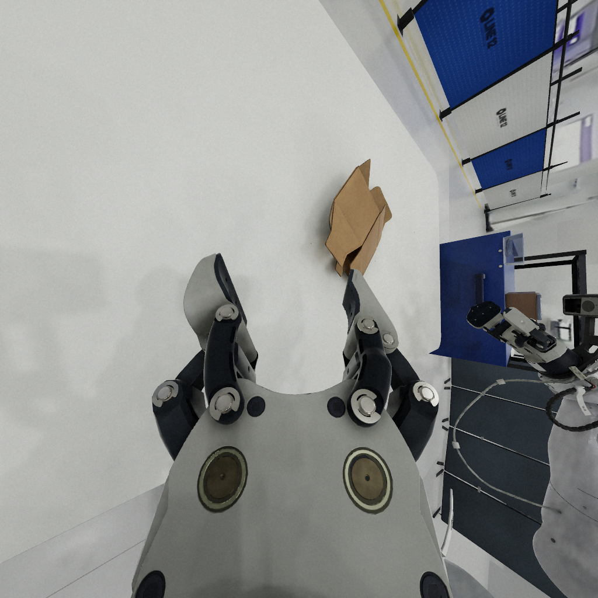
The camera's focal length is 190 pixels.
What's the distance between point column 301, row 344 and point column 153, row 421?
A) 15.8 centimeters B) 8.2 centimeters C) 4.3 centimeters D) 30.4 centimeters
A
hey which is further back, the clear plastic box at column 510, row 257 or the brown cardboard carton at column 362, row 225
A) the brown cardboard carton B) the clear plastic box
B
Please tell me the depth of point column 301, row 344 as seen from the camera.
A) 35.6 centimeters B) 25.2 centimeters
B
What's the distance from my viewpoint to point column 135, row 105?
A) 14.8 centimeters B) 27.1 centimeters C) 49.6 centimeters
A
depth from camera for point column 153, row 421
A) 15.2 centimeters B) 8.2 centimeters C) 4.4 centimeters
A
I'd like the distance from the camera to point column 424, row 323.
A) 110.6 centimeters B) 56.1 centimeters
B
Is point column 326, row 254 in excess of 20 centimeters from the lens?
A) Yes B) No
A
Checking: how far is point column 238, row 242 from my camera right now?
A) 20.0 centimeters B) 12.0 centimeters
A
